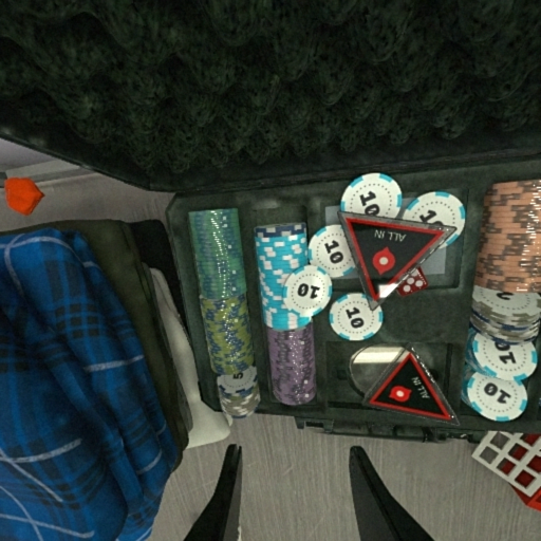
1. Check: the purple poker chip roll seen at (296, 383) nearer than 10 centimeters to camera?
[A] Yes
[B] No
[B] No
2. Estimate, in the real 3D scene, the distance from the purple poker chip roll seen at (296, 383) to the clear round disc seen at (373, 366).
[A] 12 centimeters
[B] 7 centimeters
[B] 7 centimeters
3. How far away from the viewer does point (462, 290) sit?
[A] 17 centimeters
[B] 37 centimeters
[A] 17 centimeters
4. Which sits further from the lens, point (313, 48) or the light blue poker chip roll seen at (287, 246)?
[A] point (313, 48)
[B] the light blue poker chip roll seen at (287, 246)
[B] the light blue poker chip roll seen at (287, 246)
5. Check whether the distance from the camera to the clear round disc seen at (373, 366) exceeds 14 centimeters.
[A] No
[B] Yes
[B] Yes
